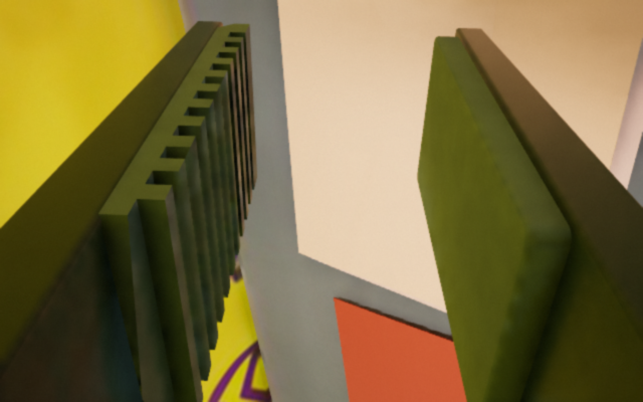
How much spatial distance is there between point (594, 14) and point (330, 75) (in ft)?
0.271

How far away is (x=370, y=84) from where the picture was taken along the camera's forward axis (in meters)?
0.178

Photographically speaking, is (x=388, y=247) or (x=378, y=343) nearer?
(x=388, y=247)

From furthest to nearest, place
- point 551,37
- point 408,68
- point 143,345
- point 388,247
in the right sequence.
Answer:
point 388,247, point 408,68, point 551,37, point 143,345

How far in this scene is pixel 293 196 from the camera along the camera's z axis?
223mm

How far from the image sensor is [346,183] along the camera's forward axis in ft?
0.664

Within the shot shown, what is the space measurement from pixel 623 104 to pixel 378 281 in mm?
112

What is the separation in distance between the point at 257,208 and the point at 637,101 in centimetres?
15.5

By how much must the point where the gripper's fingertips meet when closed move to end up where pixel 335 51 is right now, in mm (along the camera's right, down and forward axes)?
(2, -34, 97)

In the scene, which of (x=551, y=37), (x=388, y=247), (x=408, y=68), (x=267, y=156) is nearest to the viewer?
(x=551, y=37)

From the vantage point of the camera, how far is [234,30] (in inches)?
2.90

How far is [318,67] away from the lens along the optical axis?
18.7 cm

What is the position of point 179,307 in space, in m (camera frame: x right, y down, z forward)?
(-0.011, 0.008, 0.045)

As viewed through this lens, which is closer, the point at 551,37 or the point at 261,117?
the point at 551,37

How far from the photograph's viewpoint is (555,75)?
140 mm

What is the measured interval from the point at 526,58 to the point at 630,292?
12.4 centimetres

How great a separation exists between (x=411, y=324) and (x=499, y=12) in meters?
0.125

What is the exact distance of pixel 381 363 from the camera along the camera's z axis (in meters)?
0.242

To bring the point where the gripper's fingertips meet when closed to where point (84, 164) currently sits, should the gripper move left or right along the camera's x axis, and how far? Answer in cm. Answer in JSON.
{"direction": "left", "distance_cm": 2.0}

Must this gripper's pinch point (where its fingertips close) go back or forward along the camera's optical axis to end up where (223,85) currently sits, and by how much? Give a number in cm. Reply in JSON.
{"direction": "back", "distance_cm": 2.3}

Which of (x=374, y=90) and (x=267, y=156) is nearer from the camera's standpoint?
(x=374, y=90)

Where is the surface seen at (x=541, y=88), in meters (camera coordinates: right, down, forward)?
(0.056, -0.029, 0.144)

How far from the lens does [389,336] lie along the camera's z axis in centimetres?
23.0

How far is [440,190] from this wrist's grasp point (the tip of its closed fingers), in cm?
2.2

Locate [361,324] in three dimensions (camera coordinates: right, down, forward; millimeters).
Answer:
(17, 52, 238)

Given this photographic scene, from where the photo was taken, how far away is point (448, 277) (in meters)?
0.063

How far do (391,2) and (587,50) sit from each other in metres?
0.056
